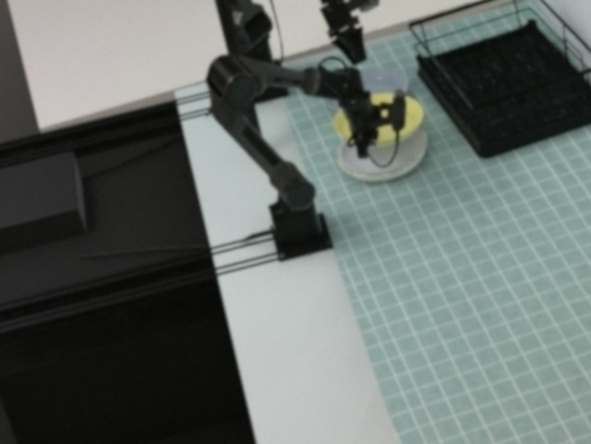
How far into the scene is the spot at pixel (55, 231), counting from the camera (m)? 3.64
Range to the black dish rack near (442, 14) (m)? 3.82
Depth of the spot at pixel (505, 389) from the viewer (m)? 2.98
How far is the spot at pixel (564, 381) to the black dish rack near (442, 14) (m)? 1.14
